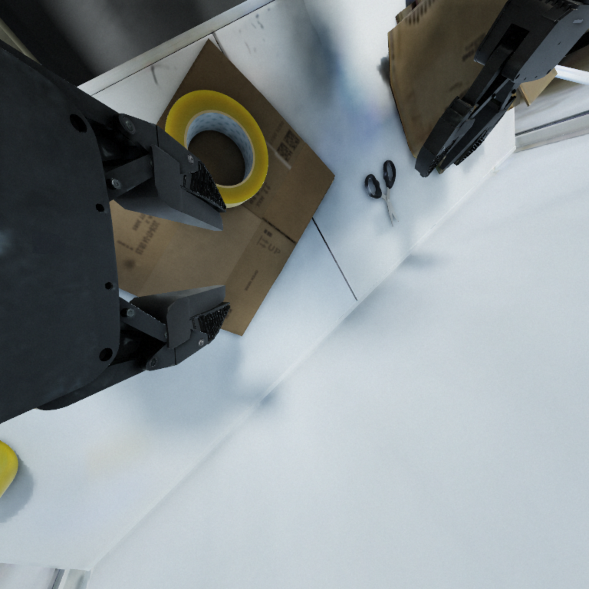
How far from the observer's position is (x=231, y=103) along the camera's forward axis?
0.24 m

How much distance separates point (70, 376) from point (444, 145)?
0.40m

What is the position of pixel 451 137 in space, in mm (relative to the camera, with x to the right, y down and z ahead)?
(202, -202, 266)

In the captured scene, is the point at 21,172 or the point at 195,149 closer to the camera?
the point at 21,172

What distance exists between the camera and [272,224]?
0.34 meters

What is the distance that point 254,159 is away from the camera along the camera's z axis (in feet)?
0.88

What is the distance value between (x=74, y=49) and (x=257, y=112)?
425 millimetres

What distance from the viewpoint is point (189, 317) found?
0.13 m

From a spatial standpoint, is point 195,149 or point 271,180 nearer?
point 195,149

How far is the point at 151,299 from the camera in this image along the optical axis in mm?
117

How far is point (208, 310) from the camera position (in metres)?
0.15

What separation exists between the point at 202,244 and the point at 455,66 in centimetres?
52.8

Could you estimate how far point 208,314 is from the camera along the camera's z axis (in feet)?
0.48

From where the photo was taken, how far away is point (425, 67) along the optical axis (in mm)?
362

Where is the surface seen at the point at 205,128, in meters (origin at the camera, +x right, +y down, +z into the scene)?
(-0.116, -0.218, 0.271)

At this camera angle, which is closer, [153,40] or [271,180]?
[271,180]

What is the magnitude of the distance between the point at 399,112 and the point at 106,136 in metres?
0.51

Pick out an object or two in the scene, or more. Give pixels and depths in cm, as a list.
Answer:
- yellow tape roll [205, 112]: 23.6 cm
- black handled scissors [372, 177]: 40.7 cm
